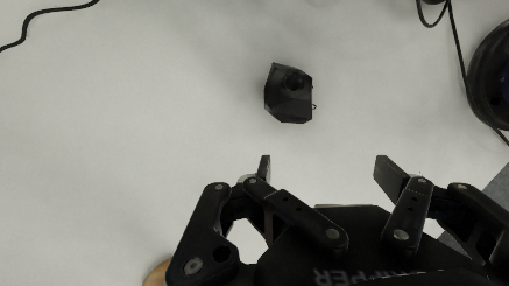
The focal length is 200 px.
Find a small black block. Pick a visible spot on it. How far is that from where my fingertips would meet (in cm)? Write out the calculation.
Where the fingertips would meet: pixel (319, 158), depth ≈ 17.4 cm
Small black block: pixel (291, 100), depth ≈ 22.5 cm
Ahead = object depth − fingertip depth = 22.5 − 17.4 = 5.1 cm
Right of the fingertips ≈ -2.2 cm
Down from the fingertips ≈ -6.2 cm
Straight-line distance = √(ahead² + right² + down²) = √(5.1² + (-2.2)² + (-6.2)²) = 8.3 cm
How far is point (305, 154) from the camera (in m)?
0.293
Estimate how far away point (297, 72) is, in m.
0.224
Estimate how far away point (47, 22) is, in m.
0.246
